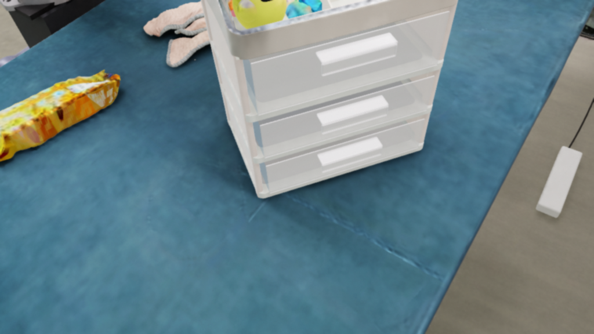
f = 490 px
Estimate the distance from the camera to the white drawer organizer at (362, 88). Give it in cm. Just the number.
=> 46.9
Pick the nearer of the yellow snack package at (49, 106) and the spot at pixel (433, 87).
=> spot at pixel (433, 87)
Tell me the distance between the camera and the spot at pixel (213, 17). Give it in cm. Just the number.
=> 45.8
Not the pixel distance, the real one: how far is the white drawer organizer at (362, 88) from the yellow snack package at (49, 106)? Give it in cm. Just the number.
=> 40.1
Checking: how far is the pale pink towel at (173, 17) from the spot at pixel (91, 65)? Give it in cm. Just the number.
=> 14.4
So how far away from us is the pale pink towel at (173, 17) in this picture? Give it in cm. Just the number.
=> 75.1
